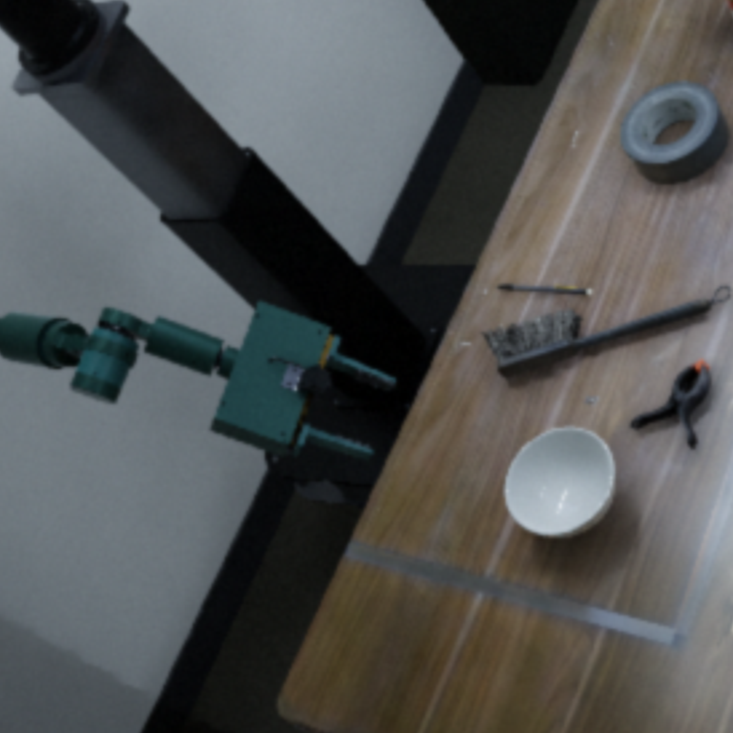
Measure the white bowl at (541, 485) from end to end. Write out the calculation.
Physical size ≈ 13.2 cm
Endpoints: (560, 428), (560, 537)
Size in pixels = 537 − 428 = 109 px
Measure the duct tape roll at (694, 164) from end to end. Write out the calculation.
Physical size ≈ 13.7 cm
Endpoints: (628, 156), (721, 109)
Size in pixels = √((721 − 628)² + (156 − 109)²) = 104 px
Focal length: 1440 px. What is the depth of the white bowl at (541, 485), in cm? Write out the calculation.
Distance from the camera = focal length × physical size / size in pixels = 1440 × 13.2 / 109 = 174.4 cm
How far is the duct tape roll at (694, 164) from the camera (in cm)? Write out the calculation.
Distance from the camera = focal length × physical size / size in pixels = 1440 × 13.7 / 104 = 189.7 cm
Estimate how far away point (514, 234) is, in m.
2.056
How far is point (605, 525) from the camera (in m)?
1.731
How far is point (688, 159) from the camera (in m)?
1.921
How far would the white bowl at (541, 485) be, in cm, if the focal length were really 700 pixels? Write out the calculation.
Distance from the camera = focal length × physical size / size in pixels = 700 × 13.2 / 109 = 84.8 cm
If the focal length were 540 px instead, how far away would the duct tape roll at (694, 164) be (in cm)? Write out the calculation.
Distance from the camera = focal length × physical size / size in pixels = 540 × 13.7 / 104 = 71.1 cm
